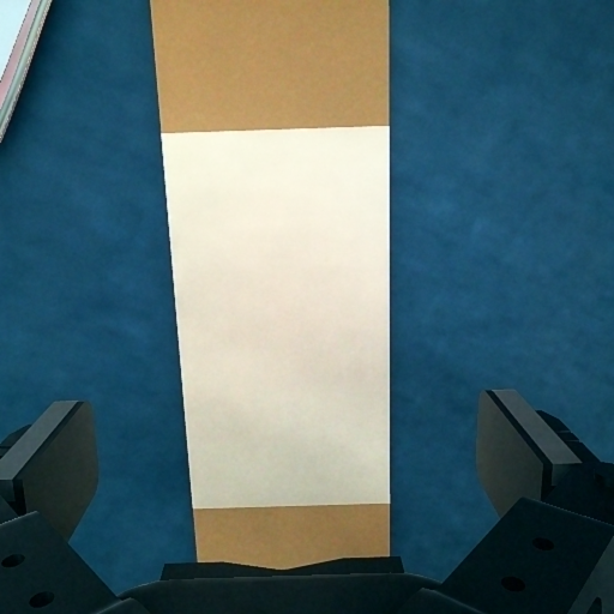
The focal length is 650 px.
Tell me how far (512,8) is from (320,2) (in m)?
0.056

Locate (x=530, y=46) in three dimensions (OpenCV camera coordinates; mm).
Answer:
(66, -77, 192)

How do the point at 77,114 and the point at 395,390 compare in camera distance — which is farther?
the point at 395,390

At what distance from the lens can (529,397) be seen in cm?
21.9

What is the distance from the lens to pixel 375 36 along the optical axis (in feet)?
0.622

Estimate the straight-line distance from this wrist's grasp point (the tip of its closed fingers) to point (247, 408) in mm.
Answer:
69

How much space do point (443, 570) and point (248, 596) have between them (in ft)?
0.588

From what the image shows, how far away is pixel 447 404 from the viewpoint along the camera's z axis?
0.721ft

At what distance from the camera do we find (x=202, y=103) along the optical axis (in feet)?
0.637

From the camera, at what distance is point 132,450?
0.224 m

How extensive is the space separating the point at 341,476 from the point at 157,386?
2.76 inches

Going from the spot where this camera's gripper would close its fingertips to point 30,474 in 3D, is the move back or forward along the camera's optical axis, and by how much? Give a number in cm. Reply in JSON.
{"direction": "back", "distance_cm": 4.2}

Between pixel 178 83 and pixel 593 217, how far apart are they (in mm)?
135

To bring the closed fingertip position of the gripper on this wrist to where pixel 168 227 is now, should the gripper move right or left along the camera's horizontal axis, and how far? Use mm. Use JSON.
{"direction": "left", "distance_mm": 39}

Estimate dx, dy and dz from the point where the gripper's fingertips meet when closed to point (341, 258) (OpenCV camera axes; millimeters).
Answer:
(15, -43, 55)

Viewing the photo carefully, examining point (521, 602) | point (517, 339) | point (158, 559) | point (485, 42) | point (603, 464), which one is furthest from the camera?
point (158, 559)

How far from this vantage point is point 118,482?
0.227 m

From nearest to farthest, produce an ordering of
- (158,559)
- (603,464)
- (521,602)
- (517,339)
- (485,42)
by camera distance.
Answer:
(521,602)
(603,464)
(485,42)
(517,339)
(158,559)

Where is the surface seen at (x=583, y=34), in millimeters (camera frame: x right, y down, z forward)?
(82, -81, 191)

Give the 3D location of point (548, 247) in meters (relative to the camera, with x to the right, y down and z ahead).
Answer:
(0.077, -0.019, 0.207)

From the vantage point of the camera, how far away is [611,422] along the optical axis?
221mm

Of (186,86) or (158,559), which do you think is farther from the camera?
(158,559)

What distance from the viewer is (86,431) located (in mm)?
138

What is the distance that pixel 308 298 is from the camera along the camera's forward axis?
209 mm

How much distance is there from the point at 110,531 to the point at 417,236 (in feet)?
0.491

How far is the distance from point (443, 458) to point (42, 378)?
13.9 centimetres

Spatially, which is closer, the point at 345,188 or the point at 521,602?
the point at 521,602
